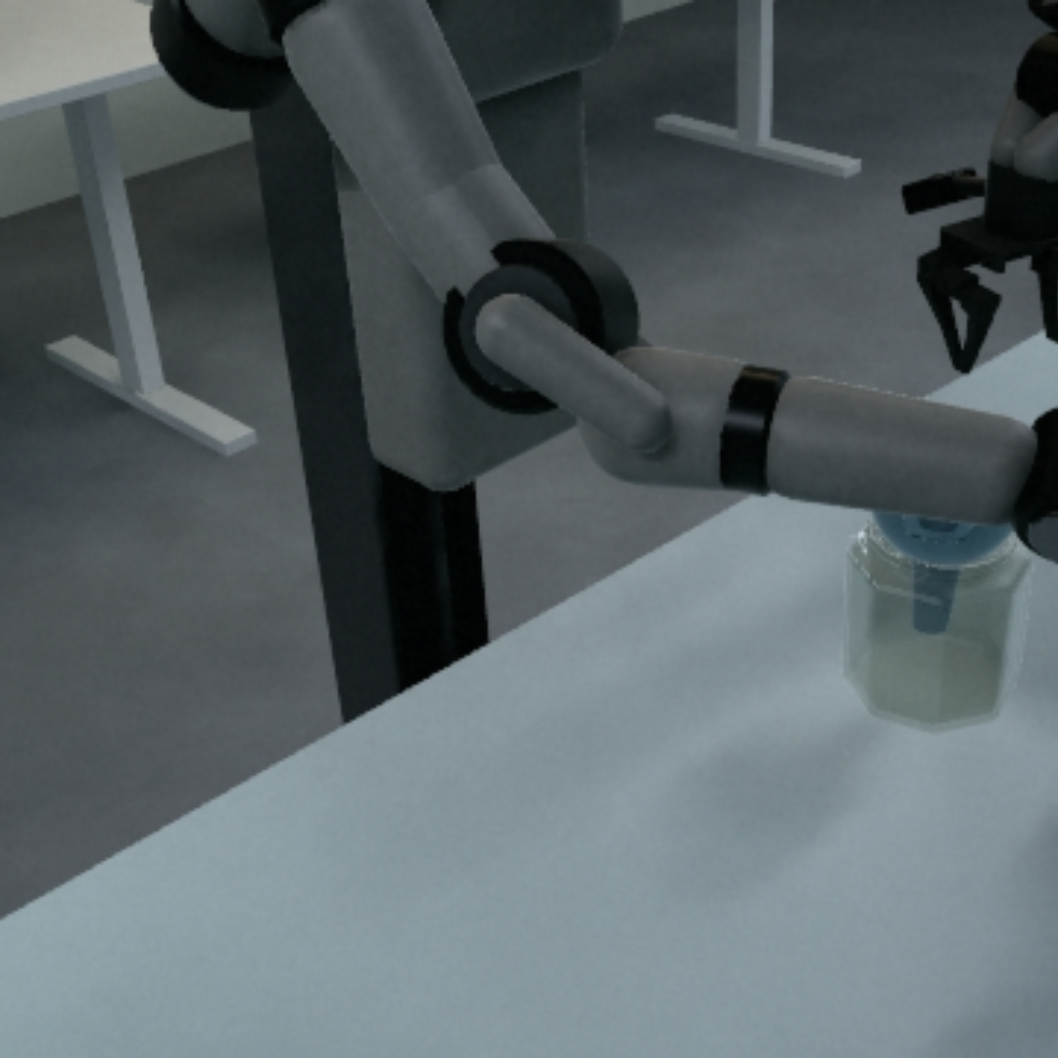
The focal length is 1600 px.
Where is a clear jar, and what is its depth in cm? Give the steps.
Pixel: (921, 656)
Opposite edges: (844, 620), (1025, 639)
Apparent size = √((1025 − 844)² + (639 − 620)²) = 182 px
True size ≈ 11.8 cm
Depth = focal length × true size ÷ apparent size = 1600 × 11.8 ÷ 182 = 103.7 cm
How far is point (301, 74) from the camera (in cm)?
82.1
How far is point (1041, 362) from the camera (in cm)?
151.6
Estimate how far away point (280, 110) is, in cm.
114.2
